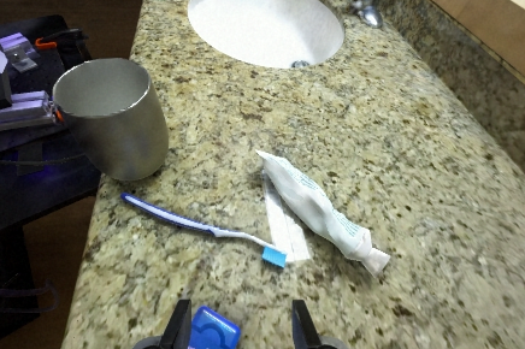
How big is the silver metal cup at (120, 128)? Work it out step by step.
Real size ≈ 12.4 cm
Edge pixels: (87, 61), (145, 176)
Size in the image = √((145 - 87)² + (176 - 61)²) = 129 px
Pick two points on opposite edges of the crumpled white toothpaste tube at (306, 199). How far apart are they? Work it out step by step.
Real size ≈ 13.3 cm
Edge pixels: (262, 160), (367, 253)
Size in the image = √((367 - 262)² + (253 - 160)²) = 140 px
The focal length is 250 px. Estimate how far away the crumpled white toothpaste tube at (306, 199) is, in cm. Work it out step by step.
Distance = focal length × real size / size in the image = 250 × 13.3 / 140 = 23.8 cm
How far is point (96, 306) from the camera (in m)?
0.215
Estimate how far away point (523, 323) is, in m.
0.234
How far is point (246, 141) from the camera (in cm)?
33.4
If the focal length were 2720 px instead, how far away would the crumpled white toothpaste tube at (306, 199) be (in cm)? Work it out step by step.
Distance = focal length × real size / size in the image = 2720 × 13.3 / 140 = 258.4 cm
